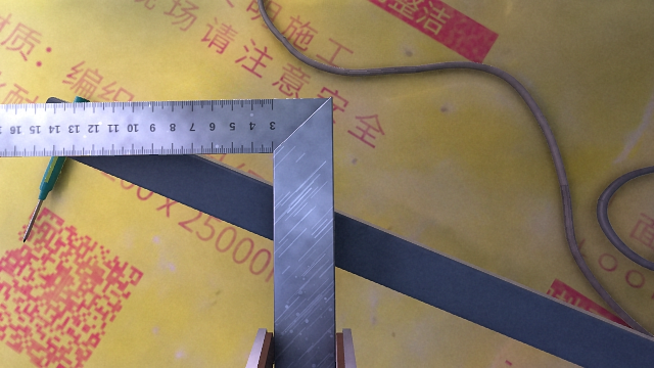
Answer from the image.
Break down the path from the hand to the dark grey metal bar at (488, 292) into its three gripper-frame parts. Right 10.4 centimetres, then up 0.0 centimetres, then forward 2.7 centimetres.
Break down the path from the hand to the grey power cord at (297, 54) into its three gripper-frame parts. Left 2.1 centimetres, then up 14.0 centimetres, then forward 20.7 centimetres.
Break down the path from the hand to the dark grey cable at (639, 172) into its three gripper-frame parts. Right 32.6 centimetres, then up 3.0 centimetres, then forward 14.5 centimetres.
